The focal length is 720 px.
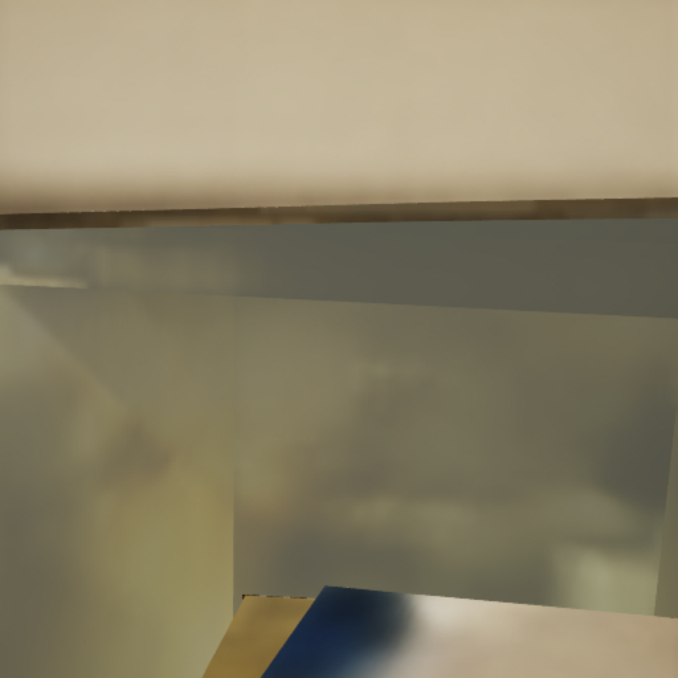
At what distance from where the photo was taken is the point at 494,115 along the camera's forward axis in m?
0.066

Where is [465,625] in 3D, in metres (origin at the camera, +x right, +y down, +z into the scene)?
(0.016, 0.035, 0.089)

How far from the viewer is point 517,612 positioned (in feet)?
0.302

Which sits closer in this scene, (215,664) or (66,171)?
(66,171)

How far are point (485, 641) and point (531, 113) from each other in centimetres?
6.1

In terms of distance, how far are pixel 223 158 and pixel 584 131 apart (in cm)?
3.3

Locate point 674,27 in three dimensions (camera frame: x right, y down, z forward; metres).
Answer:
(0.030, -0.028, 0.064)

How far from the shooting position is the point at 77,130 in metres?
0.067

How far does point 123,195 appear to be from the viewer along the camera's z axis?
0.222 feet

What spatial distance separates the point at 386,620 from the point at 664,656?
0.034 metres

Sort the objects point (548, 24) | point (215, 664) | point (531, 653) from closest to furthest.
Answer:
1. point (548, 24)
2. point (531, 653)
3. point (215, 664)

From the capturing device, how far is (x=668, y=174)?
0.217ft

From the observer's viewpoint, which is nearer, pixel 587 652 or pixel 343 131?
pixel 343 131

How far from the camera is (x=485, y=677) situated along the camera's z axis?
82mm

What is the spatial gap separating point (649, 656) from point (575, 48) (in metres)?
0.070

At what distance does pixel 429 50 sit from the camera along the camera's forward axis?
0.213ft

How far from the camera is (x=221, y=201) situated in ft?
0.221

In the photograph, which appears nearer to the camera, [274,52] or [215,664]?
[274,52]

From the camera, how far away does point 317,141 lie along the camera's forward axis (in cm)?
6.6

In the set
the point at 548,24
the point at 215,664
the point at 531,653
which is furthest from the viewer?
the point at 215,664

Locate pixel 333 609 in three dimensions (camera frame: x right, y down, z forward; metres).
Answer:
(-0.001, 0.034, 0.090)

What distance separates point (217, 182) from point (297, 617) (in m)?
0.094
